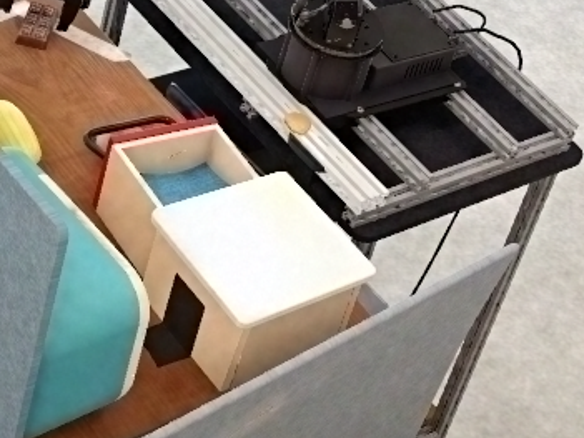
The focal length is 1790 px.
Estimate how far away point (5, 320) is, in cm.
133.2
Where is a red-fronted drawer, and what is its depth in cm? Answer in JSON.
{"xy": [123, 215], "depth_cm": 164.2}
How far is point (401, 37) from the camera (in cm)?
197.1
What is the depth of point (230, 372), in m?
1.542
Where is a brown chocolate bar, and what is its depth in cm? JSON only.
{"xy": [40, 32], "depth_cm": 184.8}
